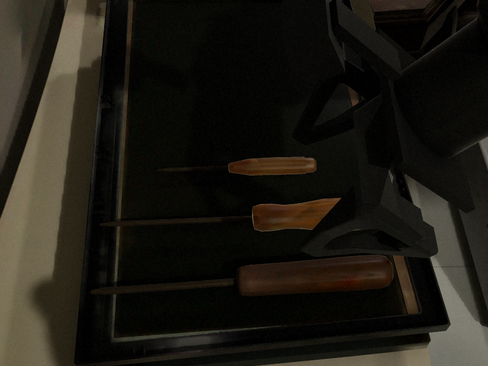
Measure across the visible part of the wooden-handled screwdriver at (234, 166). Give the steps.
Physical span ≈ 13.6 cm
Edge pixels: (160, 168), (316, 165)
Span in the image = √((316 - 160)² + (168 - 165)²) = 156 px
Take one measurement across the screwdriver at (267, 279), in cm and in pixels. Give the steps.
Physical span ≈ 22.6 cm
Edge pixels: (91, 293), (393, 270)
Span in the image = √((393 - 91)² + (293 - 270)²) = 303 px
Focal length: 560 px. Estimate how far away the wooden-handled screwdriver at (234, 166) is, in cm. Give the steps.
Depth = focal length · physical span / span in the image = 560 · 13.6 / 156 = 48.8 cm
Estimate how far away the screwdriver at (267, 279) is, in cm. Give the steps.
Depth = focal length · physical span / span in the image = 560 · 22.6 / 303 = 41.8 cm
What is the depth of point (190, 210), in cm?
47.5
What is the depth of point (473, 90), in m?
0.279
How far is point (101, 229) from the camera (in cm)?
45.4
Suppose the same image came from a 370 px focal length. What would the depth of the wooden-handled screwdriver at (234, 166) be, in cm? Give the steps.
Depth = focal length · physical span / span in the image = 370 · 13.6 / 156 = 32.3 cm
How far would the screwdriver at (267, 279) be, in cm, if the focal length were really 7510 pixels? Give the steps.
Depth = focal length · physical span / span in the image = 7510 · 22.6 / 303 = 560.2 cm
